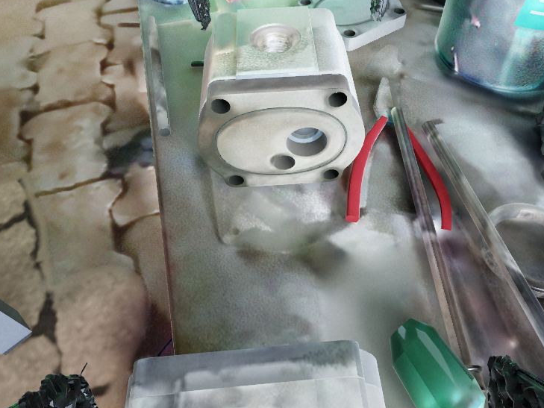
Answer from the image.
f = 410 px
Q1. Estimate how far from the lens the surface at (190, 371) is. Tell me briefly.
A1. I'd say 5.3 inches.

Q2. Give me the depth of the long dark bolt at (398, 121). Tell me briefly.
A2. Estimated at 11.7 inches.

Q3. closer one? the small green capsule at (457, 407) / the steel ring at (520, 209)
Tell me briefly.
A3. The small green capsule is the nearer one.

Q4. What's the distance to the surface at (308, 71) from the camera position? Tell me briefly.
A4. About 8.6 inches from the camera.

Q5. Could you estimate how far the surface at (7, 339) is from the camera? Tell me briefly.
A5. Close to 21.7 inches.

Q6. Which sits in front relative to the camera, the surface at (56, 403) or the surface at (478, 36)? Tell me briefly.
A6. The surface at (56, 403).

Q7. Estimate the camera's range to the surface at (428, 343). Tell me briefly.
A7. The camera is 7.5 inches from the surface at (428, 343).

